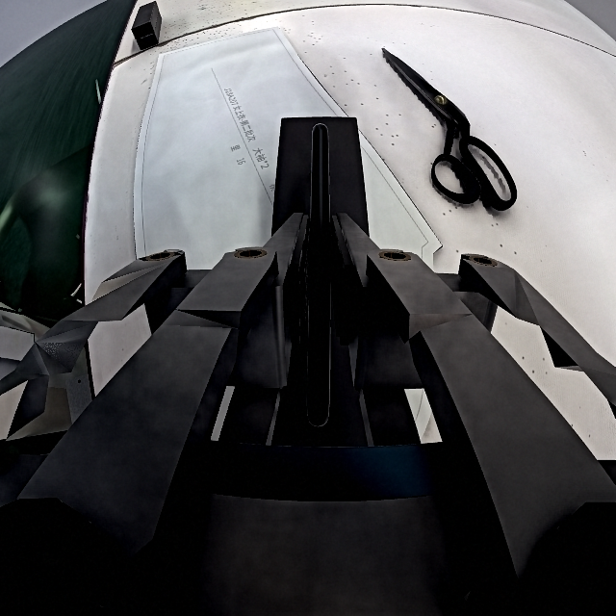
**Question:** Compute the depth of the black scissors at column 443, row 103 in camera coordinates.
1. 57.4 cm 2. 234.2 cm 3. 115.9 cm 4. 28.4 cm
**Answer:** 4

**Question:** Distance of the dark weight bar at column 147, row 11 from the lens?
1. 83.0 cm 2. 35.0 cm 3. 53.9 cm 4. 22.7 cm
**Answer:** 2

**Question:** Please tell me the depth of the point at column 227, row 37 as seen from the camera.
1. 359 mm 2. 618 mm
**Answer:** 1

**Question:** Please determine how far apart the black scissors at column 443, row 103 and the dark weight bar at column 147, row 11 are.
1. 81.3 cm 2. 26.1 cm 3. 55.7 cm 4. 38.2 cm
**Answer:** 3

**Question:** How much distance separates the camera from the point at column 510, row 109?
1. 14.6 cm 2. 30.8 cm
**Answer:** 2

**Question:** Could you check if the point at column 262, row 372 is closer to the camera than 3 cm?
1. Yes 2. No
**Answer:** 2

